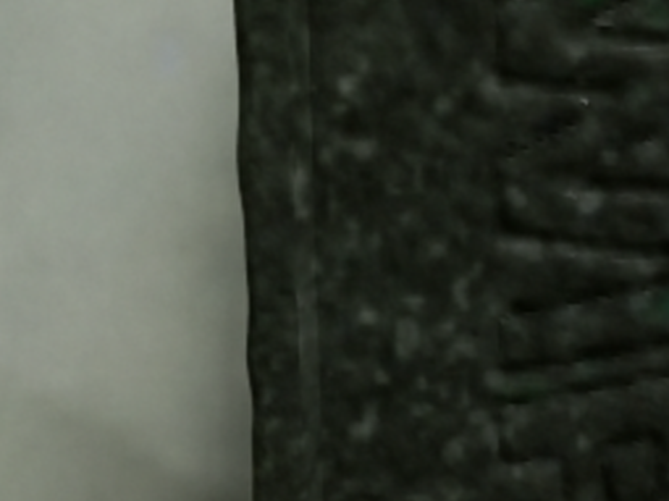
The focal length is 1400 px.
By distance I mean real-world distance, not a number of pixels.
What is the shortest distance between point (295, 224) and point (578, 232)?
1.9cm

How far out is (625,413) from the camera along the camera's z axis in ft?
0.308

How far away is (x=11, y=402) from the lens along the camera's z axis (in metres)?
0.154

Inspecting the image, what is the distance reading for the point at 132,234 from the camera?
15.2cm

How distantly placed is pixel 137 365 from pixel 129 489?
14mm

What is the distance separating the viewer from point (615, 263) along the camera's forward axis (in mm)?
93

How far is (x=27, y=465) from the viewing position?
0.154 metres

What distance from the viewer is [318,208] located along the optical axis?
9.7 cm

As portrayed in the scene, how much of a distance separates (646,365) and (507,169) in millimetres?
16

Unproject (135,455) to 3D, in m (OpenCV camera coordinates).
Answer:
(-0.022, 0.022, 0.154)

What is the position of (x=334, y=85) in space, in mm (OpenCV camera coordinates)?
(0, -11, 96)

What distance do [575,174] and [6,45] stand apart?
0.255ft

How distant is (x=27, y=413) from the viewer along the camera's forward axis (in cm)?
15.4

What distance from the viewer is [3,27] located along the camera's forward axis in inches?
5.92

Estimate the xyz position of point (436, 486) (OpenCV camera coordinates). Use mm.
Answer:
(7, 16, 97)

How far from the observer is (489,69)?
0.094 metres
